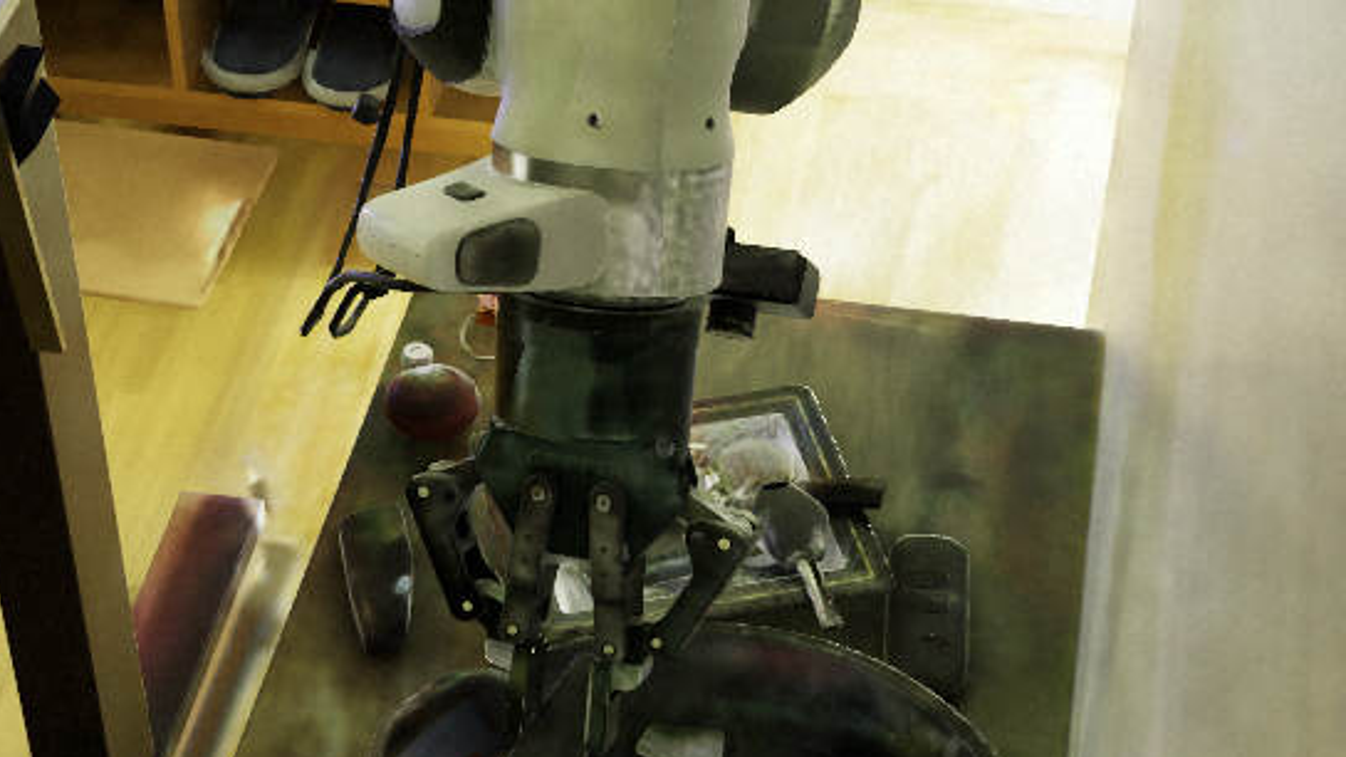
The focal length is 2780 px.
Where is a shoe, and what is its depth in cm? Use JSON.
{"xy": [238, 63], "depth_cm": 273.7}
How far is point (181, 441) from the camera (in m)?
2.467
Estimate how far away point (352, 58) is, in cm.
273.3
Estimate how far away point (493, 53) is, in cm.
99.2
